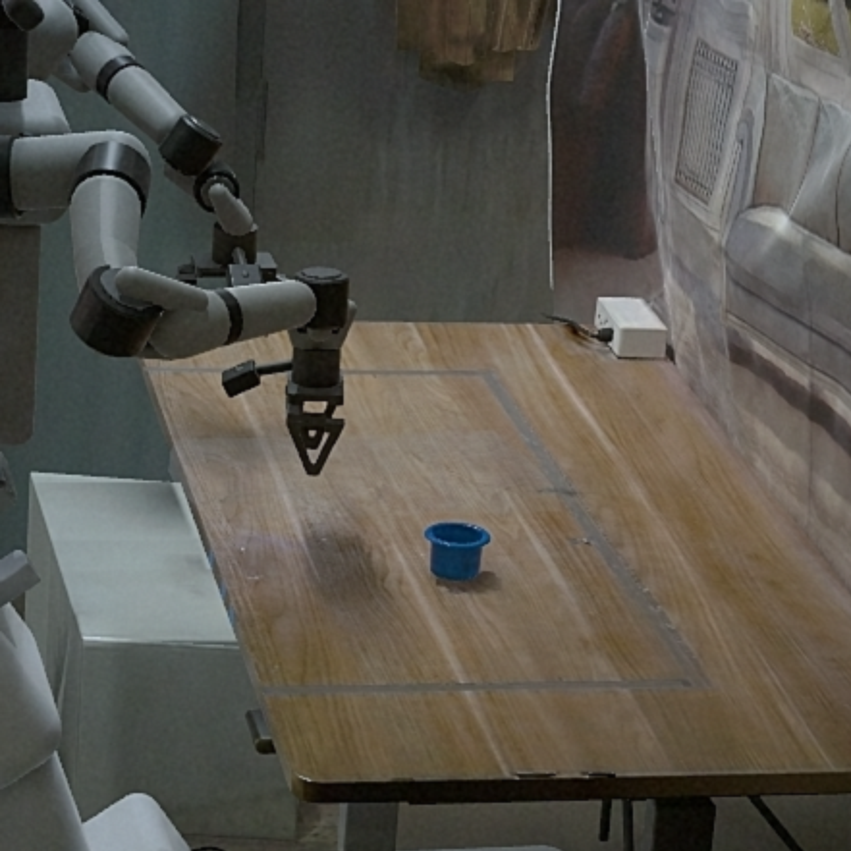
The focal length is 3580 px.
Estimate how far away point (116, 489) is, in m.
5.894
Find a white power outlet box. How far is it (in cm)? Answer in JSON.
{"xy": [641, 340], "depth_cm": 497.3}
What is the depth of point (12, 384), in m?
4.251
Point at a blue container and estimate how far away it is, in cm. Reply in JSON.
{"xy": [450, 550], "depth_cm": 414.7}
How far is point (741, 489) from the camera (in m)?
4.531
